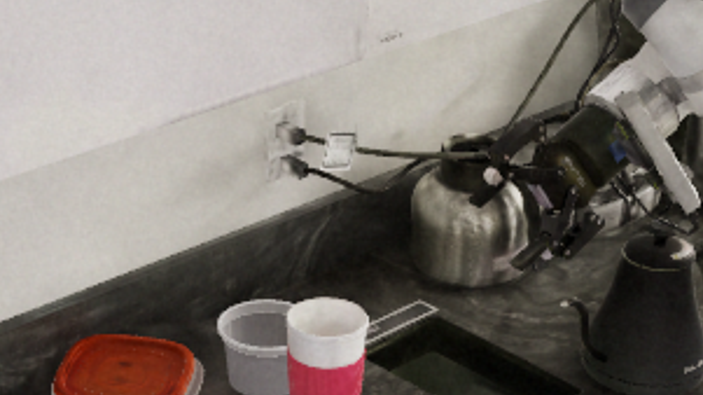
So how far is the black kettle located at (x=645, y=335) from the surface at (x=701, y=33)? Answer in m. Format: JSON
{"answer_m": 0.47}
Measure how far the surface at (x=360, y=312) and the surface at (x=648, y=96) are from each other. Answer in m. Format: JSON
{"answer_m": 0.39}
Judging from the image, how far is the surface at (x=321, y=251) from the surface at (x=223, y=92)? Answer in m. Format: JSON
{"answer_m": 0.70}
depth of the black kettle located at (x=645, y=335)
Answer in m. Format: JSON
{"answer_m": 2.00}
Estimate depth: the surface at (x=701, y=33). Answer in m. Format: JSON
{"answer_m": 1.66}
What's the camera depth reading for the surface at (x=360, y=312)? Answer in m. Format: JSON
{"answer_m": 1.87}
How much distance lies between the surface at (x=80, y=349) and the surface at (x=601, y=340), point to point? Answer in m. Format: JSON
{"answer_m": 0.62}
